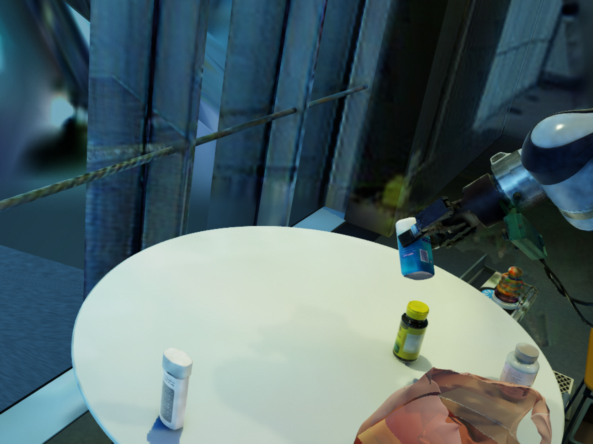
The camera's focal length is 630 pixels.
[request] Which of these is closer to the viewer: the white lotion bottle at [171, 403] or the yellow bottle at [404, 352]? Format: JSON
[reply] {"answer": "white lotion bottle"}
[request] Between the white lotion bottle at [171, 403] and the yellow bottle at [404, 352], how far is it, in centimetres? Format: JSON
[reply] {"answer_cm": 45}
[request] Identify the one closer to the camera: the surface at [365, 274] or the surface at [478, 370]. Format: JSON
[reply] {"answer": "surface at [478, 370]"}
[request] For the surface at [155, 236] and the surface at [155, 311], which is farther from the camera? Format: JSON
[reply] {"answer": "surface at [155, 236]"}
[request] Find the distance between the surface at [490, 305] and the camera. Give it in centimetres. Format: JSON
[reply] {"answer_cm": 140}
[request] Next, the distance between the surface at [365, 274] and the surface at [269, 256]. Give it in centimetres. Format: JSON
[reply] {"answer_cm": 23}
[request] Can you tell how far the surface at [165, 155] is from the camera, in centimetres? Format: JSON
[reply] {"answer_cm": 238}
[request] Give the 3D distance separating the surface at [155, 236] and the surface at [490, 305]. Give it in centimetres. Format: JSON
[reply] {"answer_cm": 159}
